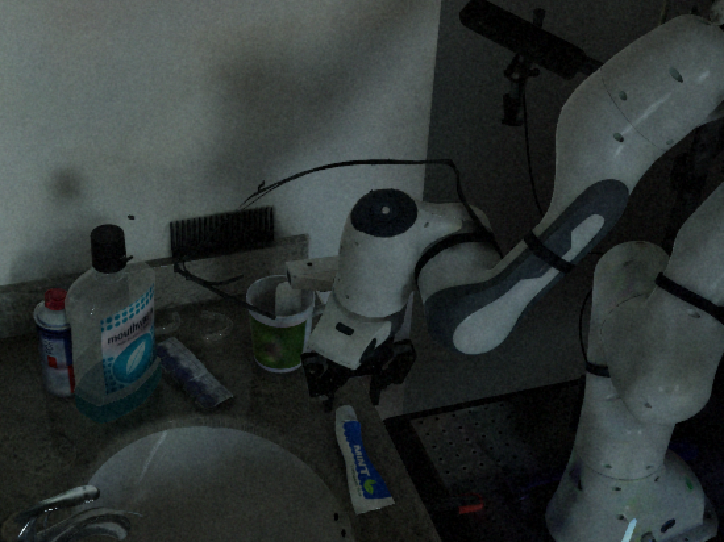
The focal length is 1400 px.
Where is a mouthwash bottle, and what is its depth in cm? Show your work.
Position in the image: (105, 347)
Edge pixels: (72, 343), (155, 337)
Span in pixels = sqrt((155 - 72)**2 + (343 - 337)**2) = 83 px
Actual span ~ 11.4 cm
Distance = focal length * actual span / span in pixels = 1400 * 11.4 / 83 = 192.3 cm
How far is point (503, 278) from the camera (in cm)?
146.0
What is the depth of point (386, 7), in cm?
183.1
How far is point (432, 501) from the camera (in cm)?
186.7
